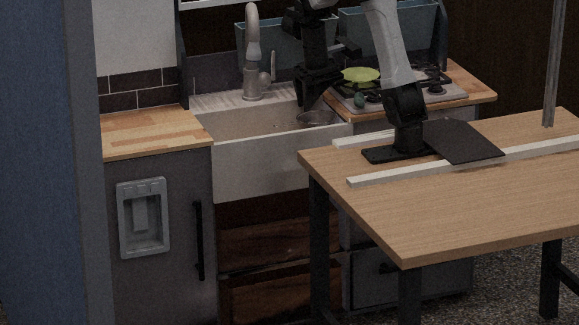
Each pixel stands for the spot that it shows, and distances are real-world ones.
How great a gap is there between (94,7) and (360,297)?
94.9cm

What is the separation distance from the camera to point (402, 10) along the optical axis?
379.5cm

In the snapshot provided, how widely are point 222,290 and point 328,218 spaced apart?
399mm

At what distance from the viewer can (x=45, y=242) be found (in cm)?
301.0

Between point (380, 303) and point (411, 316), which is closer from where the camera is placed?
point (411, 316)

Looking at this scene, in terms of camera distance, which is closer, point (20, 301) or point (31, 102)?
point (31, 102)

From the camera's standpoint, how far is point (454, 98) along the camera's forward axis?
3.69 meters

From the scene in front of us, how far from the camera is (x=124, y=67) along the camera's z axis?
11.903ft

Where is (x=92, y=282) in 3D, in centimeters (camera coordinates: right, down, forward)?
(-33.0, 20.2, 262.8)

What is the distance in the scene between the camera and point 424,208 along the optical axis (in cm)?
317.0

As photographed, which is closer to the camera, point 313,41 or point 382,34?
point 382,34

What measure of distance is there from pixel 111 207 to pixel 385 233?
0.72 m

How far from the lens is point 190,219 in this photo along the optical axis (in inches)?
140.48

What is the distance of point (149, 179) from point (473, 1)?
3.580ft

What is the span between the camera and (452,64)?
12.845ft

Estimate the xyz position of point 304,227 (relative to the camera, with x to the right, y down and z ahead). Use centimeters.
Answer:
(3.6, 15.3, 369.6)

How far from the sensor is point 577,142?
341.8 cm

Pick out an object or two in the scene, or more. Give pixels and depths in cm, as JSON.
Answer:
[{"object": "yellow-green plate", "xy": [356, 76], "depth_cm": 375.3}, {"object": "tap lever", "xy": [268, 79], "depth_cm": 371.4}, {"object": "tap spout", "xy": [250, 44], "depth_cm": 355.5}]
